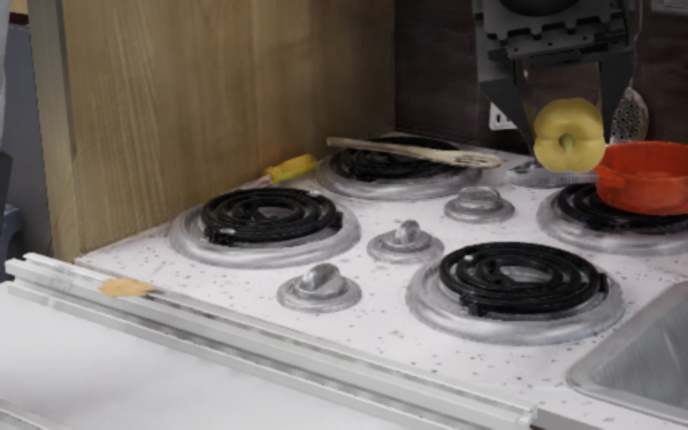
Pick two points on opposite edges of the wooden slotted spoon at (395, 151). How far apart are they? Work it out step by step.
True size ≈ 14.9 cm
Edge pixels: (327, 144), (501, 162)
Size in the image = sqrt((501 - 327)^2 + (162 - 144)^2) = 175 px
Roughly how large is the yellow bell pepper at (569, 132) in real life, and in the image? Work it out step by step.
True size ≈ 4.6 cm
Edge pixels: (569, 99), (569, 171)
Size in the image = 171 - 99 = 72 px
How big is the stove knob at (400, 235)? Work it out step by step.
True size ≈ 3.3 cm
Edge pixels: (383, 235), (431, 235)
Size in the image = 431 - 383 = 48 px
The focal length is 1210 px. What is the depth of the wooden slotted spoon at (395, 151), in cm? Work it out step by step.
Depth = focal length * true size / size in the image = 1210 * 14.9 / 175 = 103.0 cm
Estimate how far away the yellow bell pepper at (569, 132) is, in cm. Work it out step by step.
Depth = focal length * true size / size in the image = 1210 * 4.6 / 72 = 77.3 cm
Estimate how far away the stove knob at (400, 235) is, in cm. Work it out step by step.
Depth = focal length * true size / size in the image = 1210 * 3.3 / 48 = 83.2 cm
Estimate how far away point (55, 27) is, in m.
0.783
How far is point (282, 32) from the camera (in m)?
0.966
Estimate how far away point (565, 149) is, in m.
0.746
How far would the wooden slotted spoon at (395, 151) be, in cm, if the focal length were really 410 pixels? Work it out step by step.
Depth = focal length * true size / size in the image = 410 * 14.9 / 175 = 34.9 cm
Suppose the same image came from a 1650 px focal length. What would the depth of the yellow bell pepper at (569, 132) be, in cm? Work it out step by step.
Depth = focal length * true size / size in the image = 1650 * 4.6 / 72 = 105.4 cm
